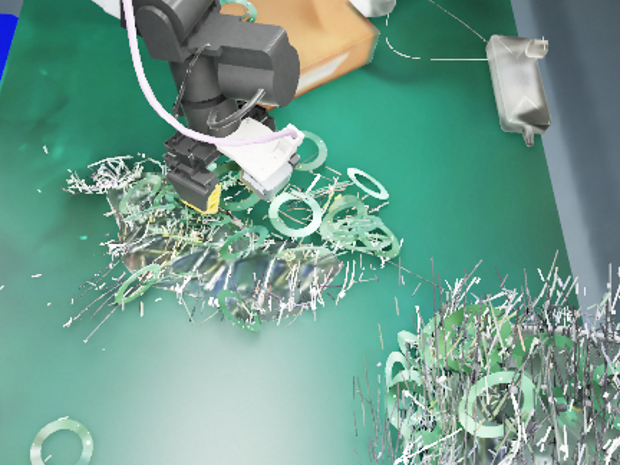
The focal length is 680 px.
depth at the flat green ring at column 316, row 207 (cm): 86.9
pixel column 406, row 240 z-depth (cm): 93.3
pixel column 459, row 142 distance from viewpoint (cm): 103.1
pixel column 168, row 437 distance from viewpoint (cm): 76.0
